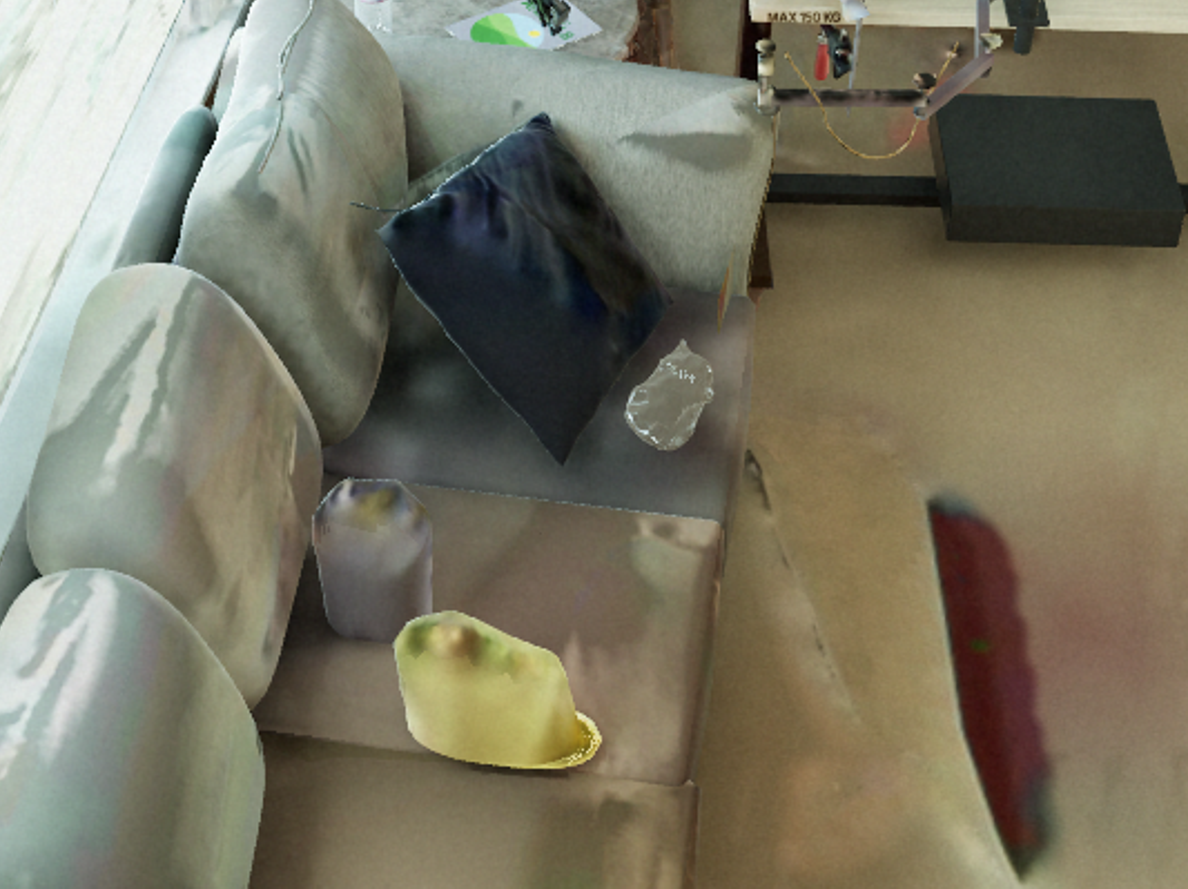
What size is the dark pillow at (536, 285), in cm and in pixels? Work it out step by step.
True size ≈ 41.2 cm
Endpoints: (457, 171), (610, 391)
Size in the image = √((610 - 457)² + (391 - 171)²) = 268 px
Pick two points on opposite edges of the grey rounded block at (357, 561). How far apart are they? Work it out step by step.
True size ≈ 16.0 cm
Endpoints: (317, 561), (432, 561)
Size in the image = 432 - 317 = 115 px
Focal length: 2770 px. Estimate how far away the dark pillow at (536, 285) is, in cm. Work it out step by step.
Distance from the camera = focal length × true size / size in the image = 2770 × 41.2 / 268 = 425.8 cm
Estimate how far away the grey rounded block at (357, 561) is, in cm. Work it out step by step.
Distance from the camera = focal length × true size / size in the image = 2770 × 16.0 / 115 = 385.4 cm
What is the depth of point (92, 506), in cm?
352.2
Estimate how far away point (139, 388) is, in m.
3.672
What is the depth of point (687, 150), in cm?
447.3
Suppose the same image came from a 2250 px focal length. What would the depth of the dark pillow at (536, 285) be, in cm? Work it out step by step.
Distance from the camera = focal length × true size / size in the image = 2250 × 41.2 / 268 = 345.9 cm
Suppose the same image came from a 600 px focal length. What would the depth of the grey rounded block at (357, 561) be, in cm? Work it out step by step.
Distance from the camera = focal length × true size / size in the image = 600 × 16.0 / 115 = 83.5 cm
